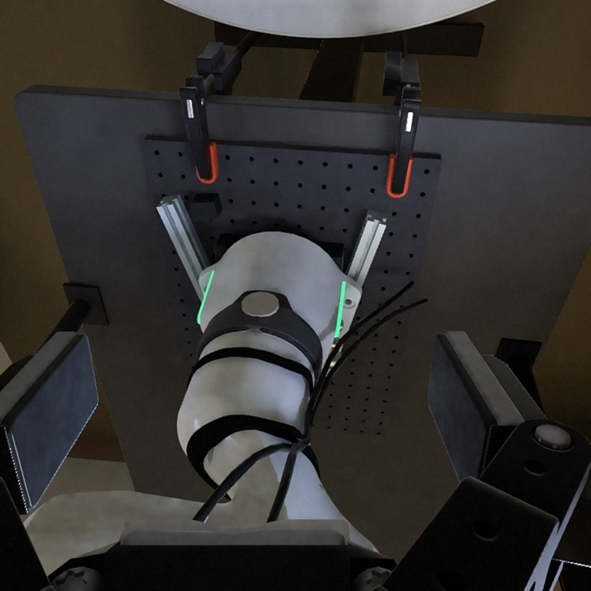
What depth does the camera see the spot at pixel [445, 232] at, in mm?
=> About 567mm from the camera.
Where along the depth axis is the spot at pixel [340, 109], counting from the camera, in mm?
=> It's 502mm away.
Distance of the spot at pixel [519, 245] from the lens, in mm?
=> Its depth is about 565mm.
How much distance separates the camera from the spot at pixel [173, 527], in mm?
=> Around 73mm.
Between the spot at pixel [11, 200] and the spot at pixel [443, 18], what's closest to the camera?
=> The spot at pixel [443, 18].
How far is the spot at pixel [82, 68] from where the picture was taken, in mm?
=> Maybe 1371mm.
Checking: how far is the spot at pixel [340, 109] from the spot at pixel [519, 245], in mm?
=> Estimated: 246mm.
